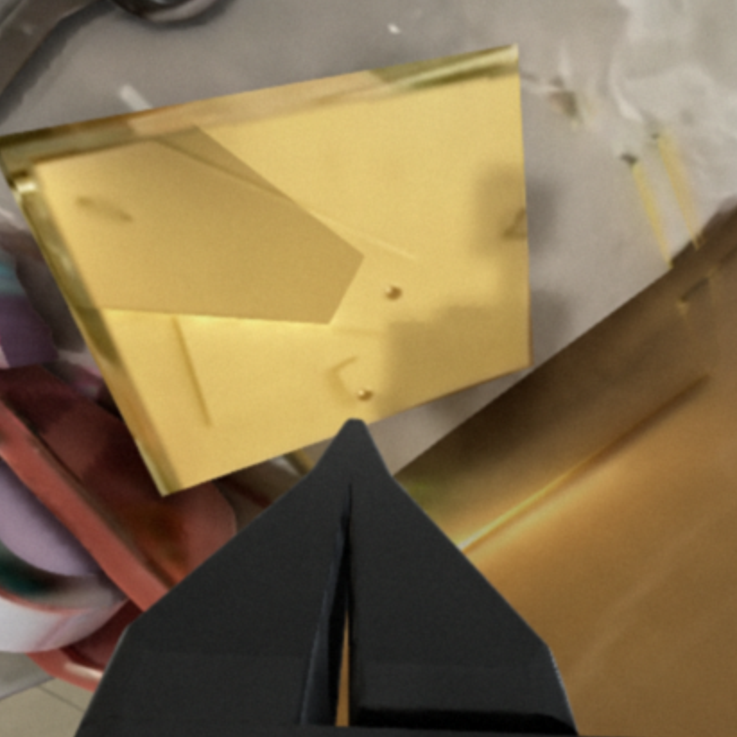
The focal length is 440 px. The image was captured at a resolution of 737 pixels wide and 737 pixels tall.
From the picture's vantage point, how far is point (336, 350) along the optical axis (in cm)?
23.8

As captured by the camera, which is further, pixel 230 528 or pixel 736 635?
pixel 230 528

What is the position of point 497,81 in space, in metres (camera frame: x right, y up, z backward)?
(0.064, 0.142, -0.213)

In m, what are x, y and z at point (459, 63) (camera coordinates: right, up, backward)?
(0.044, 0.145, -0.204)

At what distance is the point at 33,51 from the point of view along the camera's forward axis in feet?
0.637

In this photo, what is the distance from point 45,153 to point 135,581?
7.38 inches

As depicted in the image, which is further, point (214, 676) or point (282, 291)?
point (282, 291)

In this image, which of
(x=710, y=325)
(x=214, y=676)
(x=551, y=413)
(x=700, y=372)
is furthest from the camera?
(x=551, y=413)

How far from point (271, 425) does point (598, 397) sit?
12.33 inches

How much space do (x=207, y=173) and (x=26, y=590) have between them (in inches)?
7.41

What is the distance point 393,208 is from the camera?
0.219m

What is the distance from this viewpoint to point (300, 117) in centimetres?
19.2

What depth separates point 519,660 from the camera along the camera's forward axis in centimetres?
4.2

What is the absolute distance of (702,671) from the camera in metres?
0.157

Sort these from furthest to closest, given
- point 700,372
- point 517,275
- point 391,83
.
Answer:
point 700,372 > point 517,275 > point 391,83

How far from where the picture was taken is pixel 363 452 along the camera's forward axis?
9.1 cm

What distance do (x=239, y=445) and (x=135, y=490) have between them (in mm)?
59

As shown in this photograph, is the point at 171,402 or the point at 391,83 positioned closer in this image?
the point at 391,83

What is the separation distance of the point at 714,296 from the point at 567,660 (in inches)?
14.46

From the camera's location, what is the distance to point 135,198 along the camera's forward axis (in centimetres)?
18.3

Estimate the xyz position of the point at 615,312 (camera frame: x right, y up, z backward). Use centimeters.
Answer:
(27.6, 6.3, -49.1)

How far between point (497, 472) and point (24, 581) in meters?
0.324

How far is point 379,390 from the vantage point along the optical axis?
25.5 centimetres
